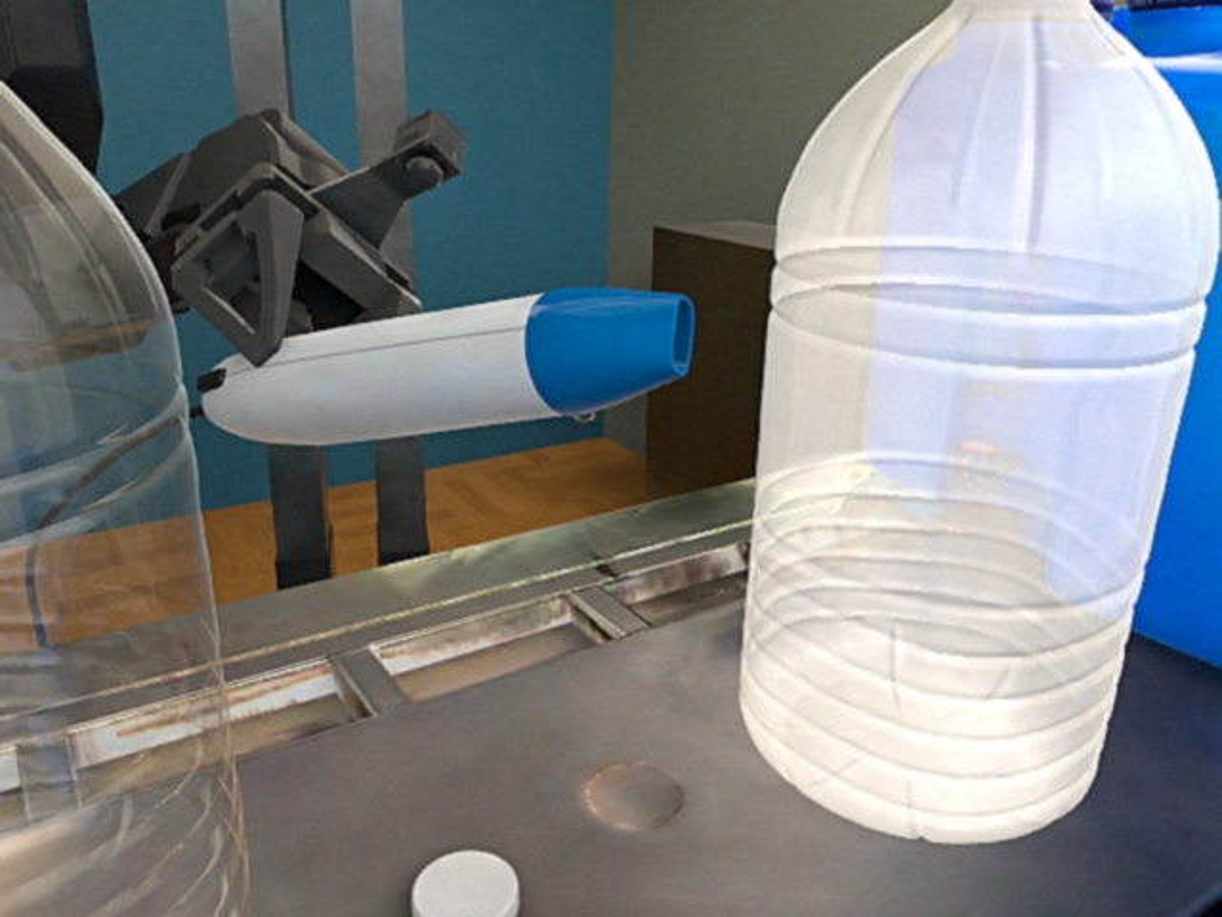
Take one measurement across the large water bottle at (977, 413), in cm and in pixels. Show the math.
Physical span ≈ 17.5 cm
Edge pixels: (764, 364), (1170, 459)
Span in pixels = √((1170 − 764)² + (459 − 364)²) = 417 px
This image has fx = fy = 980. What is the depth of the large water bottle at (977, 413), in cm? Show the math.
Distance = focal length × physical span / span in pixels = 980 × 17.5 / 417 = 41.1 cm
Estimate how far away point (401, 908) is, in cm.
43.1
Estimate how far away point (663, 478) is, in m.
2.37
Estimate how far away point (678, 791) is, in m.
0.51
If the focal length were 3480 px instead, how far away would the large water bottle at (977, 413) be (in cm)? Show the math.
Distance = focal length × physical span / span in pixels = 3480 × 17.5 / 417 = 146.0 cm
